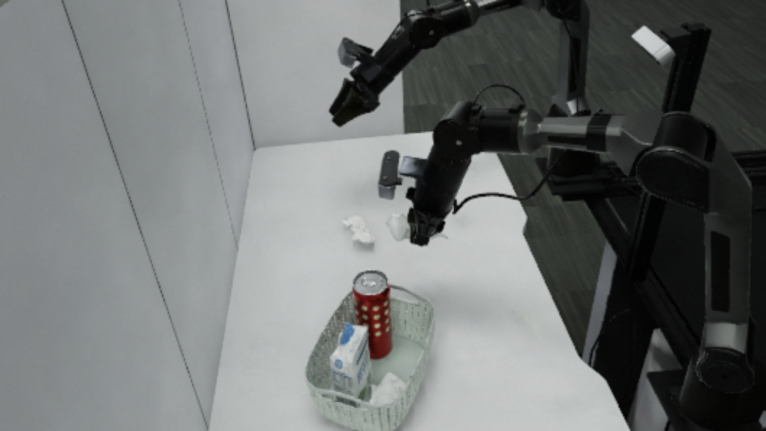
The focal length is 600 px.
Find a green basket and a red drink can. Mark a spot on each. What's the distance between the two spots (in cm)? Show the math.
Green basket: at (402, 357), depth ≈ 96.5 cm
Red drink can: at (364, 300), depth ≈ 88.2 cm
Difference across the image ≈ 12.3 cm
Depth difference = 96.5 - 88.2 = 8.3 cm
Total distance = √(difference across the image² + depth difference²) = √(12.3² + 8.3²) = 14.8 cm
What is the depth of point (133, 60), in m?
0.707
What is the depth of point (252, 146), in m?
1.512
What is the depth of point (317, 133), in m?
1.538
